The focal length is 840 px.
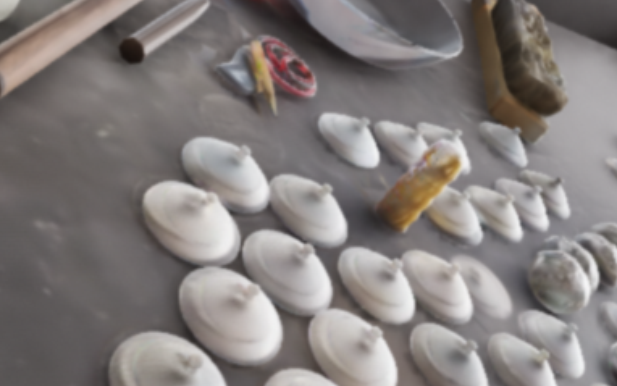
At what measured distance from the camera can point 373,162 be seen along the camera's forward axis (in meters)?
0.317

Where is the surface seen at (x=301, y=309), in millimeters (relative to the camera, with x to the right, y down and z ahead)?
(-2, 32, 231)

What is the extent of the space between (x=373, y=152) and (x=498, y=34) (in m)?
0.206

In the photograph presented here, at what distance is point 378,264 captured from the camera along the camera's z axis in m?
0.259

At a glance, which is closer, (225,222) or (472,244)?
(225,222)

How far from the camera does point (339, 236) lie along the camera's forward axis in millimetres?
267

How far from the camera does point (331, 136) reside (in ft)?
1.019

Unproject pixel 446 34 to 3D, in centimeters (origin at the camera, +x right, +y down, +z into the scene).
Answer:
(6.9, -7.9, 42.0)

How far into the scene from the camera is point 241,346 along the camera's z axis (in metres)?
0.206

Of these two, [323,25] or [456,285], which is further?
[323,25]

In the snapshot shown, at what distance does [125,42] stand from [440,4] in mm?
216

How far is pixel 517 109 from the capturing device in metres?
0.430

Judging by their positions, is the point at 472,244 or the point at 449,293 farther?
the point at 472,244

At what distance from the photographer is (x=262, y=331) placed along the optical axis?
8.27 inches

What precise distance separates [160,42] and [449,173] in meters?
0.105

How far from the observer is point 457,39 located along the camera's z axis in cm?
41.0

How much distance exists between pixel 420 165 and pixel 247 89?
67 mm
